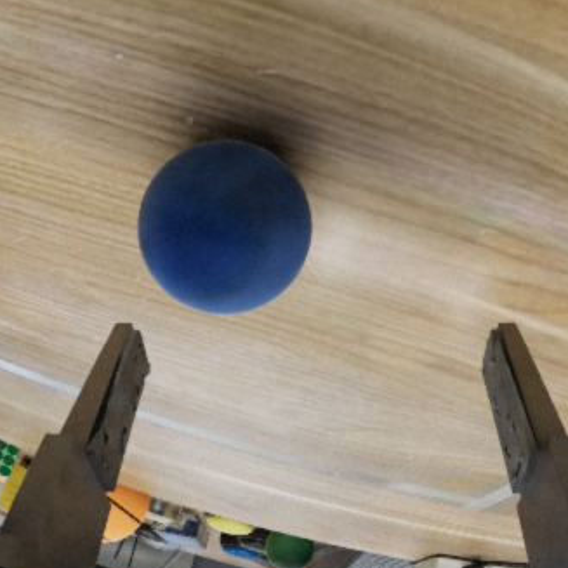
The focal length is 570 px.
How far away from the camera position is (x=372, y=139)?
183mm

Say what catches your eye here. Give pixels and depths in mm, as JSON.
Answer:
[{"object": "blue ball", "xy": [197, 207], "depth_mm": 161}]

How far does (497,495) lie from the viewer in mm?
418

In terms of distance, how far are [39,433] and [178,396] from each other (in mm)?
263

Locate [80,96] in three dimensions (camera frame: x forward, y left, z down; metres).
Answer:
(0.194, 0.075, -0.068)

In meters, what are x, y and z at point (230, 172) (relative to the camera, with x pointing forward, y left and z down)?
(0.164, 0.016, -0.032)

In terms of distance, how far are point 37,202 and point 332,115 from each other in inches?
5.83

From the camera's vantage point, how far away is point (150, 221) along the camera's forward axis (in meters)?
0.17

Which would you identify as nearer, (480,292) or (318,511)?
(480,292)

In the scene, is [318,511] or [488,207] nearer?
[488,207]

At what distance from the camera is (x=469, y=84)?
15.7cm

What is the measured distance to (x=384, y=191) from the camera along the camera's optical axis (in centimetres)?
20.0

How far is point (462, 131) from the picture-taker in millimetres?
171

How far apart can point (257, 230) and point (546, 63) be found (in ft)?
0.32

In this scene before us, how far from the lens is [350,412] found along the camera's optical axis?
1.130ft

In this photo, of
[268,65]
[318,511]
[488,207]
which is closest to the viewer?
[268,65]

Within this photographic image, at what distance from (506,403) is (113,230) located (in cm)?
19.1

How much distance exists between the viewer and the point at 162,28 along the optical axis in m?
0.17
